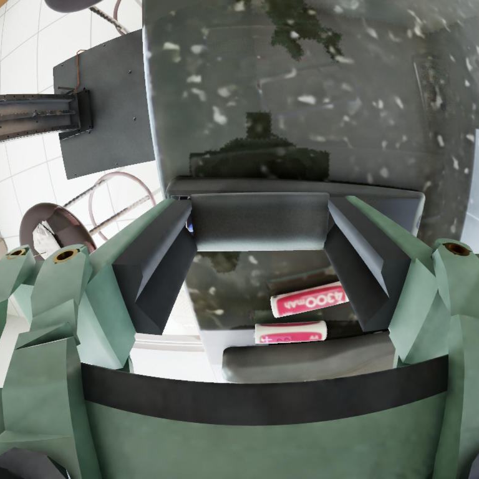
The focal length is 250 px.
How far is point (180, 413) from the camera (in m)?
0.020
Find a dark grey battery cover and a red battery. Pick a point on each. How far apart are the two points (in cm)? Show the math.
Dark grey battery cover: at (209, 216), depth: about 9.4 cm
Red battery: at (323, 294), depth: about 14.8 cm
Difference across the image: about 7.3 cm
Depth difference = 14.8 - 9.4 = 5.4 cm
Straight-line distance = sqrt(difference across the image^2 + depth difference^2) = sqrt(7.3^2 + 5.4^2) = 9.1 cm
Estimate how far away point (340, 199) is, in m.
0.091
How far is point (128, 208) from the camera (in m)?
0.895
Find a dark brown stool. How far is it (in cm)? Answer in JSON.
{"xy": [63, 226], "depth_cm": 58.3}
